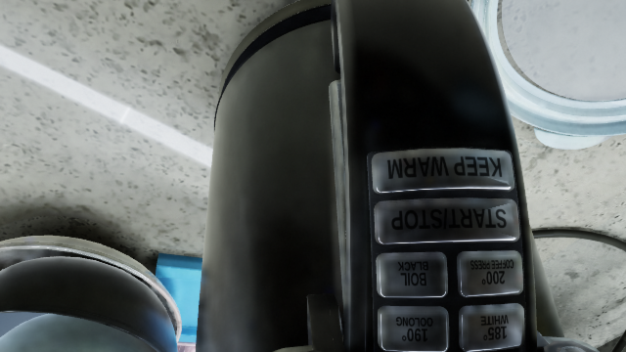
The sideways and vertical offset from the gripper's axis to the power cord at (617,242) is 8.6 inches right and 2.4 inches down.
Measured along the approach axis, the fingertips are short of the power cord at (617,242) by 10.4 inches.
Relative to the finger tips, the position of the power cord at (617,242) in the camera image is higher.
